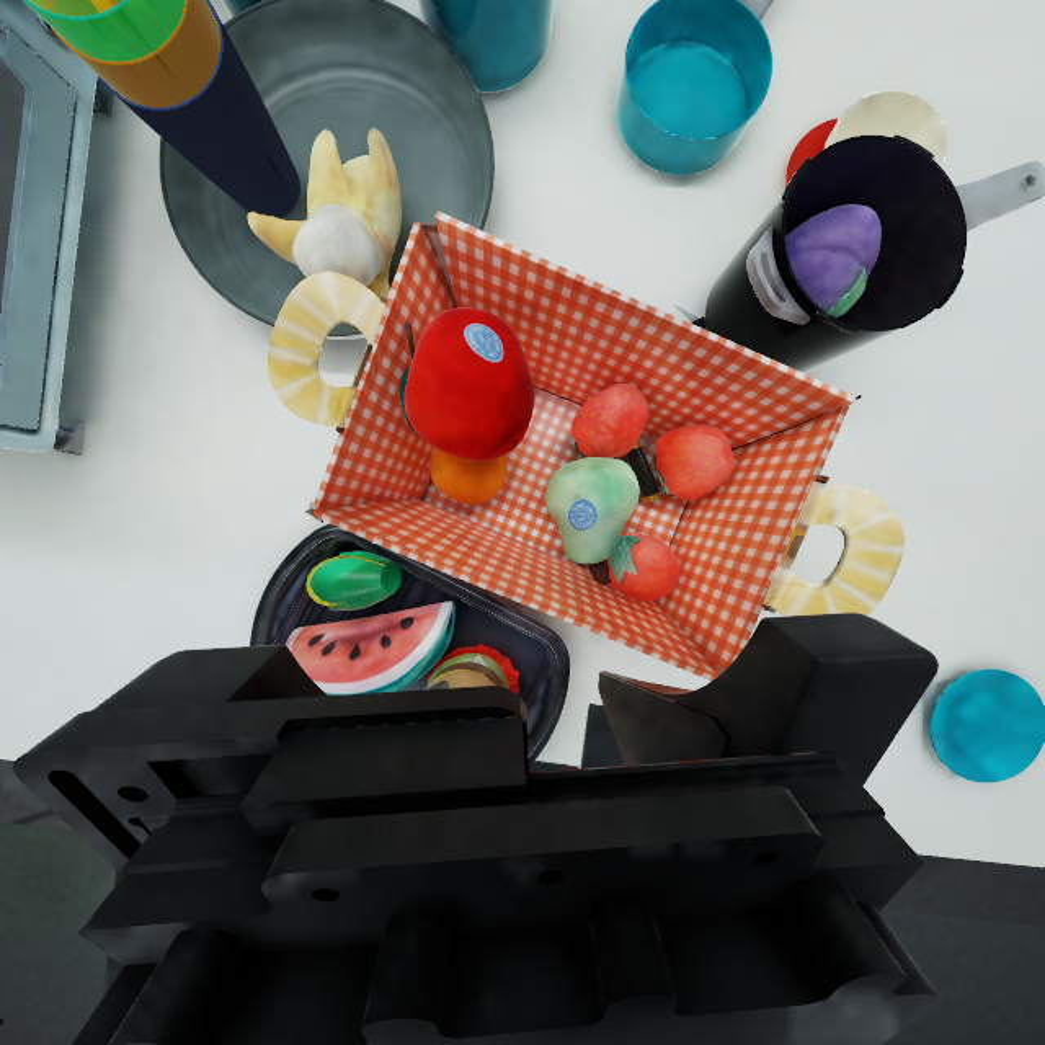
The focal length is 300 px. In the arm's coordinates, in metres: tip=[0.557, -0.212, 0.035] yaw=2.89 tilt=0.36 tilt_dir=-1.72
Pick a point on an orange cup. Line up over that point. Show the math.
Orange cup: at (188, 54)
Where the gripper would land: (524, 618)
Error right in the image ≈ -0.167 m
Error up in the image ≈ 0.341 m
Image right, in the arm's axes = (cos(yaw), sin(yaw)) = (cos(2.89), sin(2.89)) = (-0.969, 0.249)
Image up, in the arm's axes = (-sin(yaw), cos(yaw)) = (-0.249, -0.969)
Move = error right * image right + error up * image up = -0.167 * (-0.969, 0.249) + 0.341 * (-0.249, -0.969) = (0.077, -0.372) m
New position = tip + move = (0.557, -0.212) + (0.077, -0.372) = (0.634, -0.584) m
Distance to move = sqrt(0.077^2 + (-0.372)^2) = 0.380 m
Lined up before the move (within 0.02 m)? 0.380 >= 0.02, so no
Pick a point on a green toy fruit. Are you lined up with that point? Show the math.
Green toy fruit: at (590, 538)
Where the gripper would land: (524, 618)
Error right in the image ≈ 0.051 m
Error up in the image ≈ 0.065 m
Image right, in the arm's axes = (cos(yaw), sin(yaw)) = (cos(2.89), sin(2.89)) = (-0.969, 0.249)
Image up, in the arm's axes = (-sin(yaw), cos(yaw)) = (-0.249, -0.969)
Move = error right * image right + error up * image up = 0.051 * (-0.969, 0.249) + 0.065 * (-0.249, -0.969) = (-0.066, -0.050) m
New position = tip + move = (0.557, -0.212) + (-0.066, -0.050) = (0.491, -0.262) m
Distance to move = sqrt((-0.066)^2 + (-0.050)^2) = 0.083 m
Lined up (within 0.02 m)? 0.083 >= 0.02, so no
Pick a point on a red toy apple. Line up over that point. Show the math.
Red toy apple: at (472, 384)
Where the gripper would land: (524, 618)
Error right in the image ≈ -0.018 m
Error up in the image ≈ 0.148 m
Image right, in the arm's axes = (cos(yaw), sin(yaw)) = (cos(2.89), sin(2.89)) = (-0.969, 0.249)
Image up, in the arm's axes = (-sin(yaw), cos(yaw)) = (-0.249, -0.969)
Move = error right * image right + error up * image up = -0.018 * (-0.969, 0.249) + 0.148 * (-0.249, -0.969) = (-0.019, -0.148) m
New position = tip + move = (0.557, -0.212) + (-0.019, -0.148) = (0.538, -0.360) m
Distance to move = sqrt((-0.019)^2 + (-0.148)^2) = 0.149 m
Lined up before the move (within 0.02 m)? 0.149 >= 0.02, so no
